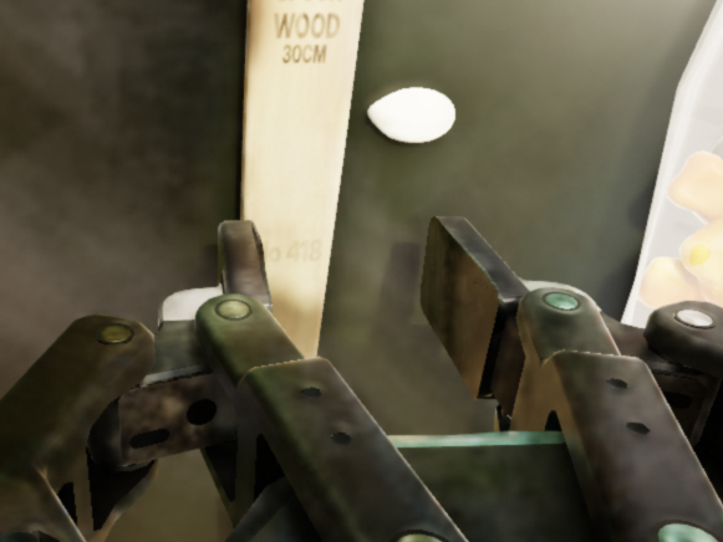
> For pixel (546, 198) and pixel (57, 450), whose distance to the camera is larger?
Pixel (546, 198) is further.
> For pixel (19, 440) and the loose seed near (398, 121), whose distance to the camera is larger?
The loose seed near (398, 121) is further.
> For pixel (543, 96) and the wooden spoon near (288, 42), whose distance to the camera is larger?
Pixel (543, 96) is further.
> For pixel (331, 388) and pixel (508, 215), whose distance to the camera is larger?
Pixel (508, 215) is further.
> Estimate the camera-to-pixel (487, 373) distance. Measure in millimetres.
That's 147 mm.
